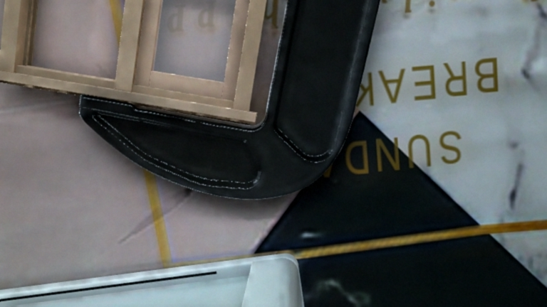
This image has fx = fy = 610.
Question: In this picture, how far from the camera is the spot at pixel column 245, row 210 (m)?
Answer: 0.343m

Question: What distance is the spot at pixel column 497, row 239 from the camera at (m)?
Answer: 0.340m

Question: Estimate the distance from the camera to the spot at pixel column 390, row 185. Answer in m.
Answer: 0.338m

Question: the depth at the spot at pixel column 403, row 188 (m)?
Answer: 0.338m

Question: How far is the spot at pixel column 135, row 225 from me, looking through this camera (m)?
Answer: 0.347m

